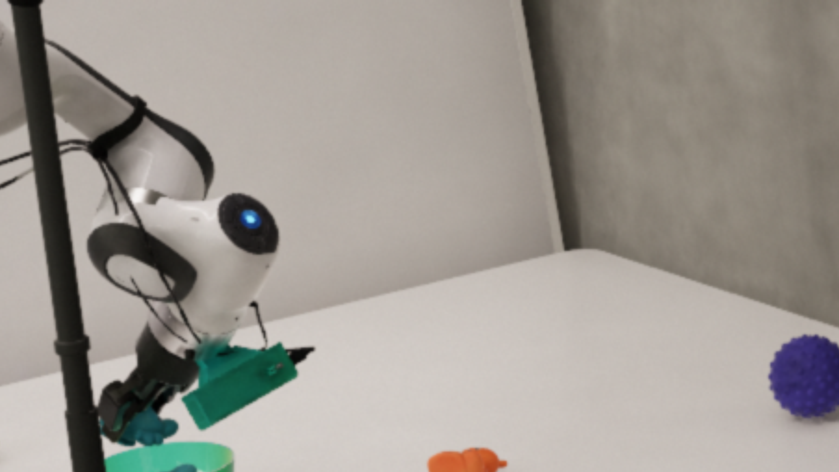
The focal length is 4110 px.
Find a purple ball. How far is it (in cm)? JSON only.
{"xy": [819, 365], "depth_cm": 430.4}
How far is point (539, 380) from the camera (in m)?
4.631
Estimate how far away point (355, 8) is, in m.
5.011
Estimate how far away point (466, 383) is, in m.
4.656
